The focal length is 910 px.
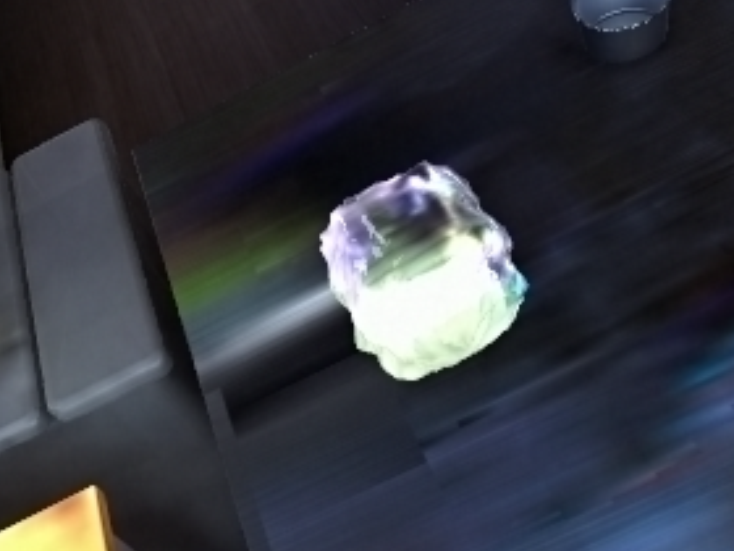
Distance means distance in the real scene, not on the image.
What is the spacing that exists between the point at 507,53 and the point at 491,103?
0.072 m

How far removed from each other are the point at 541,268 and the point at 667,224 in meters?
0.108

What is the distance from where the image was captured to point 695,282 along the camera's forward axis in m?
0.769

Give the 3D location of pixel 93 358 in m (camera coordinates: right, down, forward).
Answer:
(-0.314, 0.094, 1.009)

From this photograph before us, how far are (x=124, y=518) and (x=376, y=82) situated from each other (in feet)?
2.172

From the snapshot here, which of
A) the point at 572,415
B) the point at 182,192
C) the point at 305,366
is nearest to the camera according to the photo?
the point at 572,415

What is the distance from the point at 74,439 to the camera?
1048 mm

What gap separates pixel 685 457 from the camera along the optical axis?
684mm

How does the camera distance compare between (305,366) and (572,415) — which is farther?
(305,366)

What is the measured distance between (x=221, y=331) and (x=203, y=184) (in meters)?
0.211

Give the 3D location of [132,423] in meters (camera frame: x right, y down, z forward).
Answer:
(-0.283, 0.178, 1.062)

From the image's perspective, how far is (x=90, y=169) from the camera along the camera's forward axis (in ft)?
3.988

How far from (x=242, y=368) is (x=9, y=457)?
384mm

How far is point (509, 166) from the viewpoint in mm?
899

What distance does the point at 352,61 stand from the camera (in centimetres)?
106.3

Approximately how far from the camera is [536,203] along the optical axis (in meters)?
0.863

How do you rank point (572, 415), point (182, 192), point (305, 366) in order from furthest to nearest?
point (182, 192) > point (305, 366) > point (572, 415)

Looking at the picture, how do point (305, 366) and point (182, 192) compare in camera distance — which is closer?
point (305, 366)

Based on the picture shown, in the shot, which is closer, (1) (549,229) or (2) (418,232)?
(2) (418,232)

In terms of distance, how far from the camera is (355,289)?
2.448 feet

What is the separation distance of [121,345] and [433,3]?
52.9 cm

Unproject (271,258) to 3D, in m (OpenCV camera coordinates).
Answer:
(-0.098, -0.017, 0.916)

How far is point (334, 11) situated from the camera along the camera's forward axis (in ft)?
7.972
